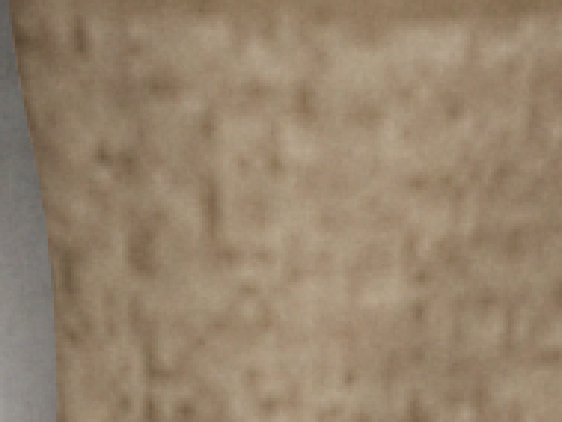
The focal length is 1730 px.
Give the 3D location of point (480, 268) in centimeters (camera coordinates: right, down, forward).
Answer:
(1.7, 0.5, 14.7)

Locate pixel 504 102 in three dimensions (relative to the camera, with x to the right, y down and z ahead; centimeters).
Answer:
(1.8, -0.9, 14.0)

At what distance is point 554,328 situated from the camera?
152 millimetres

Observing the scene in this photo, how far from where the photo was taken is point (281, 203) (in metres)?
0.139

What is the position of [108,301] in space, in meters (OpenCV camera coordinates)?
(-0.014, 0.008, 0.145)

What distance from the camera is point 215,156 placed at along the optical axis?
5.42 inches

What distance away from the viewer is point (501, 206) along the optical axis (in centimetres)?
14.5

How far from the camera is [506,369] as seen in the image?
0.496 feet

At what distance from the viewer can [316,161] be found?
138 millimetres

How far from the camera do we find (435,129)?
5.46 inches

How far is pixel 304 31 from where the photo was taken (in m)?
0.134

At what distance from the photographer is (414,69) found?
0.136 m
